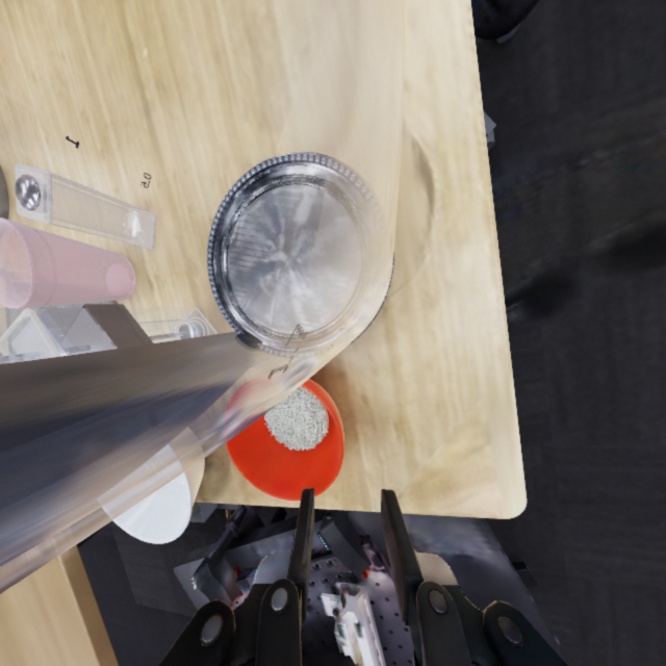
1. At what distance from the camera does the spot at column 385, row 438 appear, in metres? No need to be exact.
0.20 metres
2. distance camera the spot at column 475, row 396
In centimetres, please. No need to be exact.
18 centimetres
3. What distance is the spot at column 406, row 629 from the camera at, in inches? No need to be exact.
12 inches
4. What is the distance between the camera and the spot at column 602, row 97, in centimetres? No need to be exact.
65 centimetres
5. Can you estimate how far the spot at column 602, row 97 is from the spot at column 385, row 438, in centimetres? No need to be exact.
128 centimetres
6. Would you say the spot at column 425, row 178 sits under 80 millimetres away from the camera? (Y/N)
N
